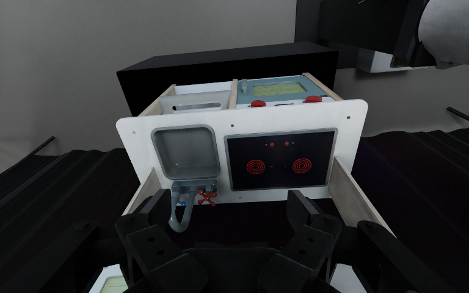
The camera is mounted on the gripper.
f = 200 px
Measured across, the sink basin comes to 16.2cm.
The camera sees the sink basin at a depth of 59.4cm.
